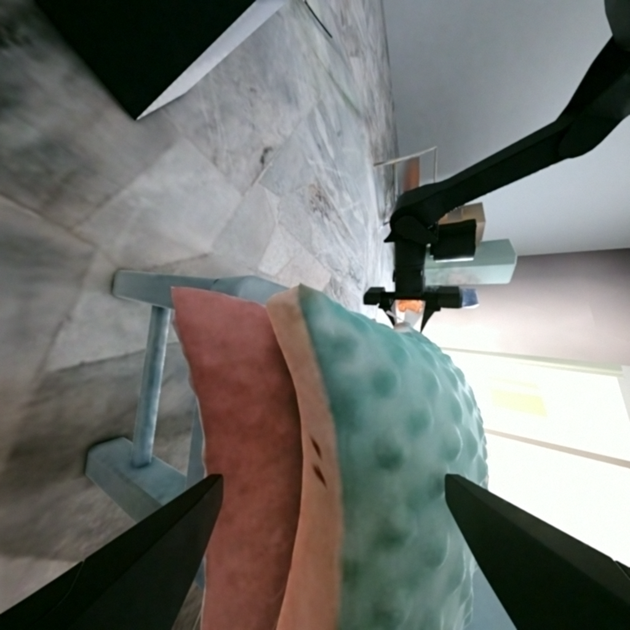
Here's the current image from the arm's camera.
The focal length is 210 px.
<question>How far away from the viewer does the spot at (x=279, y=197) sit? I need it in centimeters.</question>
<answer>66.5</answer>
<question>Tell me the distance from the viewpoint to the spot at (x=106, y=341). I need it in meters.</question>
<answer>0.329</answer>
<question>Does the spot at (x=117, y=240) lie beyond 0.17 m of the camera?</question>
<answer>yes</answer>
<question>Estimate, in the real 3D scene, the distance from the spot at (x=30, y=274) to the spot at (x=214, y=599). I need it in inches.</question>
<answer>15.8</answer>
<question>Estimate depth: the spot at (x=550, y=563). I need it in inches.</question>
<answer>1.6</answer>
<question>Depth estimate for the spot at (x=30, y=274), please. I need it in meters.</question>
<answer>0.264</answer>
